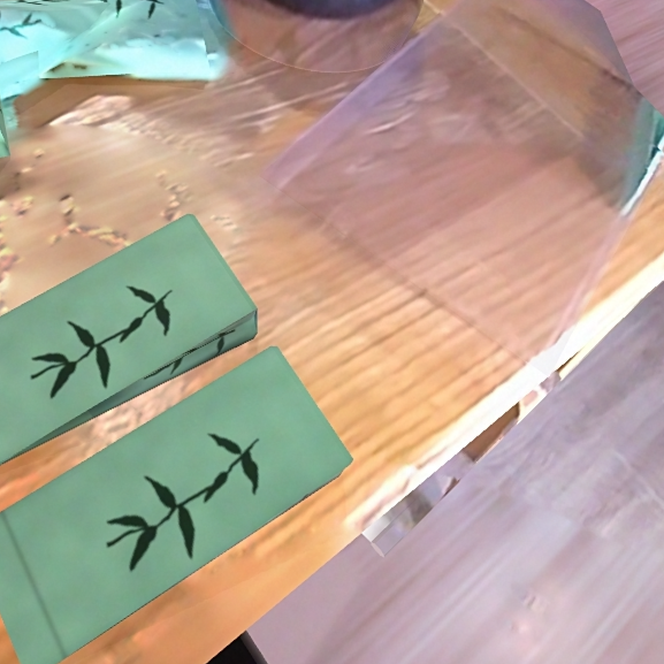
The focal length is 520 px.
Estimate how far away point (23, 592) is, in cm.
18.2
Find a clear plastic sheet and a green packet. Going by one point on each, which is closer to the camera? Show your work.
Clear plastic sheet: at (489, 192), depth ≈ 30.9 cm
Green packet: at (115, 550), depth ≈ 18.6 cm
Compare the depths: 18.6 < 30.9
Answer: green packet
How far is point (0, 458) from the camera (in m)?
0.198
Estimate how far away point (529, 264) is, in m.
0.290
